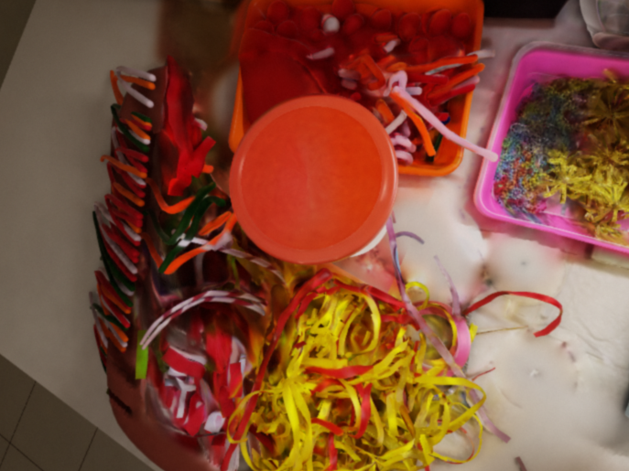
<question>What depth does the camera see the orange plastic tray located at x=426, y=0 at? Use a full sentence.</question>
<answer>Looking through the camera, the orange plastic tray located at x=426, y=0 is about 30.8cm away.</answer>
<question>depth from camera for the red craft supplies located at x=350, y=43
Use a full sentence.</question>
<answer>The range from the camera to the red craft supplies located at x=350, y=43 is 32.1cm.</answer>
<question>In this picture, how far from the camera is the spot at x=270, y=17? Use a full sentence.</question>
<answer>Seen from the camera, the spot at x=270, y=17 lies at a depth of 34.4cm.</answer>
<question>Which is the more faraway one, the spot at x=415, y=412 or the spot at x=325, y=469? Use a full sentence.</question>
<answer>Comparing how far the spot at x=415, y=412 and the spot at x=325, y=469 are from the camera, the farther is the spot at x=415, y=412.</answer>
